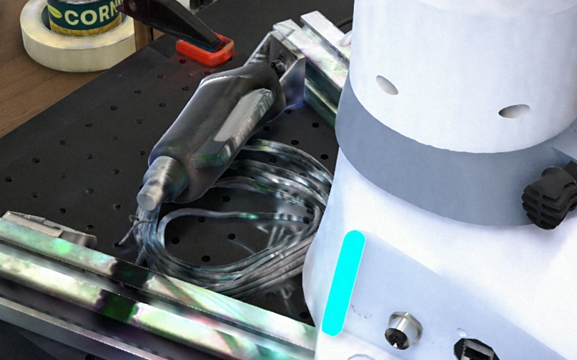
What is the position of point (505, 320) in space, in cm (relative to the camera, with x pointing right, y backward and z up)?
(9.7, -49.5, -6.3)

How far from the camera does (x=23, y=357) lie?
2.056 ft

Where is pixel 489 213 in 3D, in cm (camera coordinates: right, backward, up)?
(8.8, -48.3, -1.5)

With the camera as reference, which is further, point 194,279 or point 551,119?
point 194,279

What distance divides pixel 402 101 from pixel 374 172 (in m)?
0.044

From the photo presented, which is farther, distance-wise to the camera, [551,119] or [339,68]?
[339,68]

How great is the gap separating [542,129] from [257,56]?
356mm

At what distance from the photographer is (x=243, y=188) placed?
28.13 inches

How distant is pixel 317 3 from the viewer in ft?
3.014

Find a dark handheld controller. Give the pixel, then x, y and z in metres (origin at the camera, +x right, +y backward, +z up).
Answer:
(197, 136), at (-0.056, -0.669, 0.026)

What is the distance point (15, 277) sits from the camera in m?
0.597

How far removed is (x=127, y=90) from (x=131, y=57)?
6.1 cm

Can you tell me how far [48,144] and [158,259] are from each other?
0.152m

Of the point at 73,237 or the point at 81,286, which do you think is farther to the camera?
the point at 73,237

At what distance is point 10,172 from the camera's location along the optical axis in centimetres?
72.9

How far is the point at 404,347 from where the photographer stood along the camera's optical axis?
527 mm

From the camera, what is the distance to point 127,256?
26.50 inches

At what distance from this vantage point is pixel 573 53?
1.487 feet
